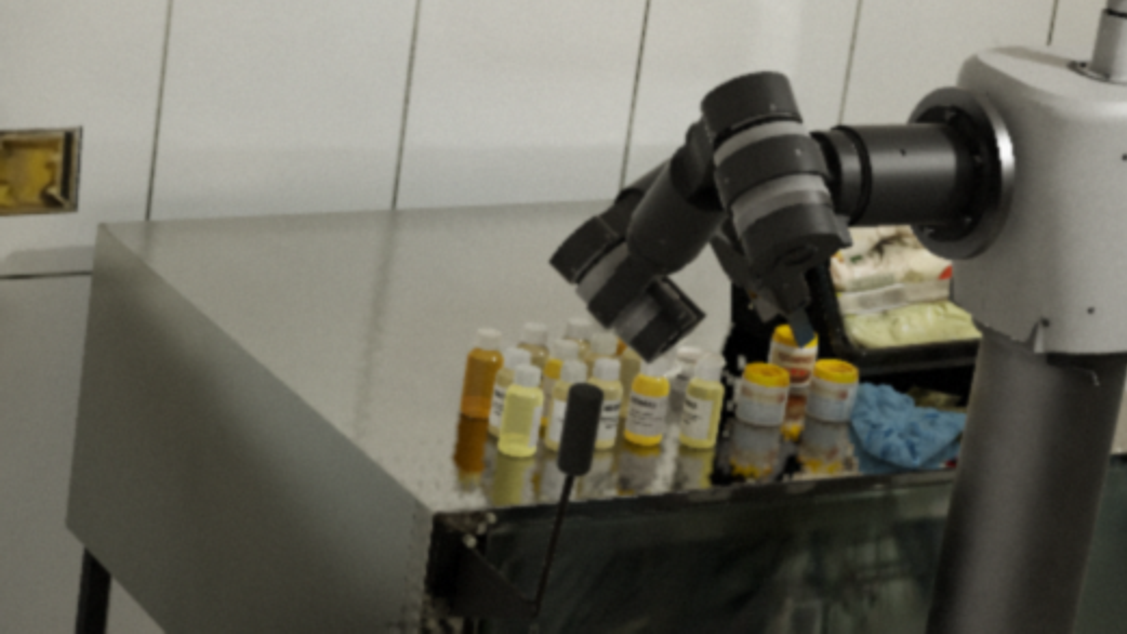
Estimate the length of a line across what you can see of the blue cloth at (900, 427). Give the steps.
True size ≈ 12.3 cm
Opposite edges: (852, 409), (947, 445)
Size in the image = sqrt((947 - 852)^2 + (445 - 409)^2) = 102 px
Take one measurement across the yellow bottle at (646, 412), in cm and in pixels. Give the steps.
True size ≈ 7.8 cm
Opposite edges: (641, 443), (652, 376)
Size in the image = sqrt((652 - 641)^2 + (443 - 376)^2) = 68 px
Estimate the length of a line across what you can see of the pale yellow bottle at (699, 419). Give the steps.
True size ≈ 7.9 cm
Opposite edges: (695, 447), (706, 380)
Size in the image = sqrt((706 - 695)^2 + (447 - 380)^2) = 68 px
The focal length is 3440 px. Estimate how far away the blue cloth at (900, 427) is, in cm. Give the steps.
Depth = focal length * true size / size in the image = 3440 * 12.3 / 102 = 414.8 cm
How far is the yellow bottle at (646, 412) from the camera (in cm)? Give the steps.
Depth = focal length * true size / size in the image = 3440 * 7.8 / 68 = 394.6 cm
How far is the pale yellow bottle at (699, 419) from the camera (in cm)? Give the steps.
Depth = focal length * true size / size in the image = 3440 * 7.9 / 68 = 399.6 cm
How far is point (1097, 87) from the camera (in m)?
3.479
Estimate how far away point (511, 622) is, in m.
3.721
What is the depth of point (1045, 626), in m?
3.659
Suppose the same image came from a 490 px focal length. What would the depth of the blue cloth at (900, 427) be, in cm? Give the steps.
Depth = focal length * true size / size in the image = 490 * 12.3 / 102 = 59.1 cm
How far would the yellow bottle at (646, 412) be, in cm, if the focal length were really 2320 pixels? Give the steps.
Depth = focal length * true size / size in the image = 2320 * 7.8 / 68 = 266.1 cm
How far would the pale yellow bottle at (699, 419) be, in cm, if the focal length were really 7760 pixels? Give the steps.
Depth = focal length * true size / size in the image = 7760 * 7.9 / 68 = 901.5 cm
